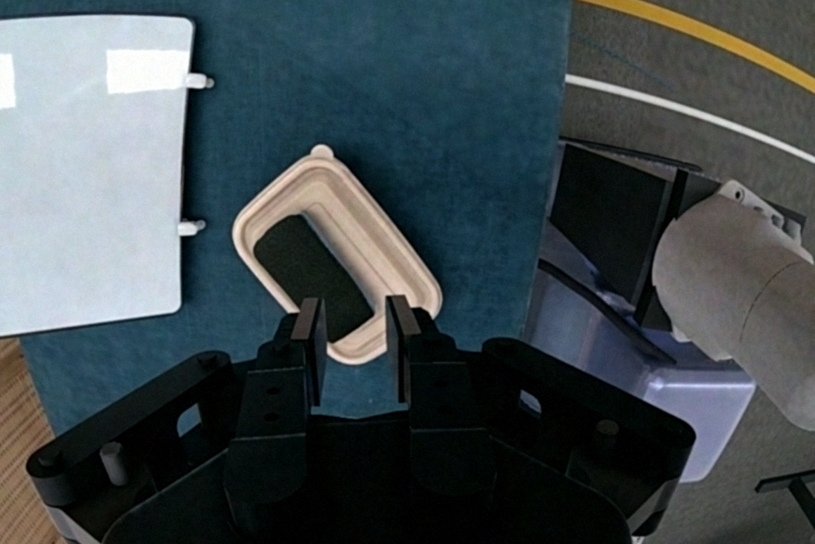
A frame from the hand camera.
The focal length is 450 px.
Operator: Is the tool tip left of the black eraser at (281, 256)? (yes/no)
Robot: No.
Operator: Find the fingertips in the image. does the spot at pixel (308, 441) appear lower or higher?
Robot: In the image, the spot at pixel (308, 441) appears lower than the fingertips.
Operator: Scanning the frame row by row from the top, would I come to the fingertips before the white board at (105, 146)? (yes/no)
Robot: No.
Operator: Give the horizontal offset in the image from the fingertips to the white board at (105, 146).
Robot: Best guess: 22.1 centimeters left.
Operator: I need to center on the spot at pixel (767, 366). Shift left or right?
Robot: My answer: right.
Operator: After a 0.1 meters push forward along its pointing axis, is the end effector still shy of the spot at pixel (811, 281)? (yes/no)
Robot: No.
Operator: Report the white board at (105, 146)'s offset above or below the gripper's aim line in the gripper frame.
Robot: It's 7.5 centimeters up.
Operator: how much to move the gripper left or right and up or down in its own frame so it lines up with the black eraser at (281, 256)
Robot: It's 5.8 centimeters left and 2.6 centimeters down in the gripper's frame.
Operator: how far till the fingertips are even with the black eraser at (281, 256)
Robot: Looks like 21.1 centimeters.
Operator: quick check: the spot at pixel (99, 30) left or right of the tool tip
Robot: Should be left.
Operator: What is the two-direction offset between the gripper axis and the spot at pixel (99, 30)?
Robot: To line the gripper up with the spot at pixel (99, 30) in its own frame, it should move 21.7 centimeters left and 17.9 centimeters up.
